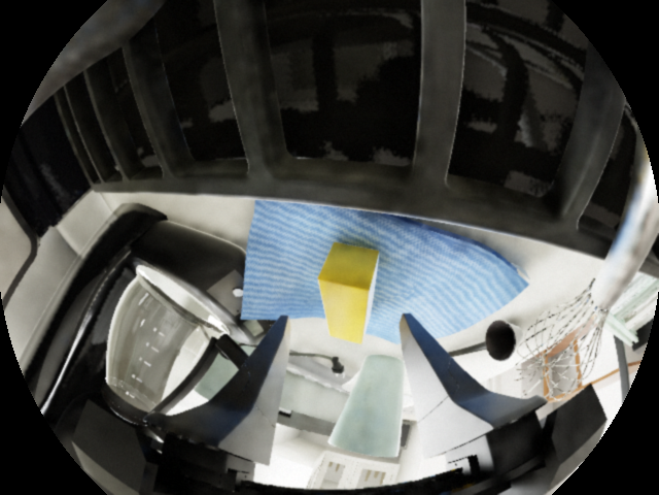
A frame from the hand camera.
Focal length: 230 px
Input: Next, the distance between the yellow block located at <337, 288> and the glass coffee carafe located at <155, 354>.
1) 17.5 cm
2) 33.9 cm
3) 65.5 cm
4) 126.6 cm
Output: 1)
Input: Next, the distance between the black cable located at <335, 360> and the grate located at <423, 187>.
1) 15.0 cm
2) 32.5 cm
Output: 2)
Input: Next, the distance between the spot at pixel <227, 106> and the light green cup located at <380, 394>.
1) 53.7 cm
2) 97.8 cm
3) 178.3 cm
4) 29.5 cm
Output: 4)
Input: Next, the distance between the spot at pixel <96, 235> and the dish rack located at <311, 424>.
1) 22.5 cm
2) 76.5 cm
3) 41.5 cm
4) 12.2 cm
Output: 3)
